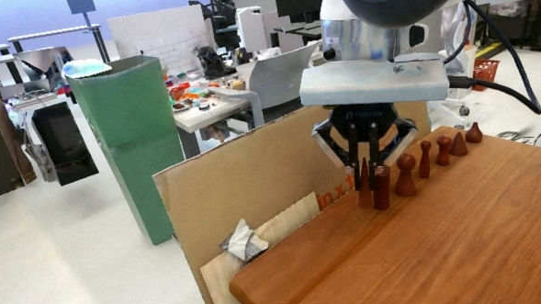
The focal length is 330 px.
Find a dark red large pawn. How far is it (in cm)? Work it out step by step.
Pixel: (406, 164)
Edges: (405, 152), (405, 197)
Span in the image = 197 - 152 = 45 px
Real span ≈ 7.7 cm
Depth = focal length · real span / span in the image = 330 · 7.7 / 45 = 56.5 cm
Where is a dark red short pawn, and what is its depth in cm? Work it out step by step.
Pixel: (443, 139)
Edges: (443, 166), (444, 135)
Span in the image = √((444 - 443)² + (166 - 135)²) = 31 px
Real span ≈ 6.0 cm
Depth = focal length · real span / span in the image = 330 · 6.0 / 31 = 63.9 cm
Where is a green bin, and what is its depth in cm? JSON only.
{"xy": [133, 148], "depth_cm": 138.3}
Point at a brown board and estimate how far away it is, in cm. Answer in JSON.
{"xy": [219, 199], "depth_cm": 45.6}
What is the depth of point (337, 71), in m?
0.330
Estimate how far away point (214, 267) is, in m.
0.451
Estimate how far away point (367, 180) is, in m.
0.456
